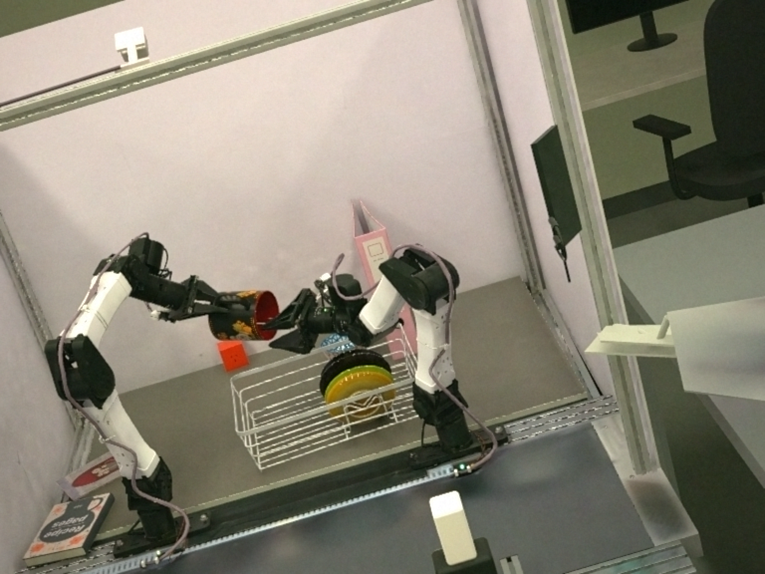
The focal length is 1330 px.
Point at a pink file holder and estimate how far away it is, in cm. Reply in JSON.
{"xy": [375, 248], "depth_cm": 298.7}
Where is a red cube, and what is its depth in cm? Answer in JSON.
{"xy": [234, 356], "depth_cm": 328.9}
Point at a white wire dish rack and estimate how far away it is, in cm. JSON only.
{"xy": [304, 356], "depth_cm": 297.6}
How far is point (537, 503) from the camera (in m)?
2.366
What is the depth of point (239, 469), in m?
2.799
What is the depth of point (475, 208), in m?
3.280
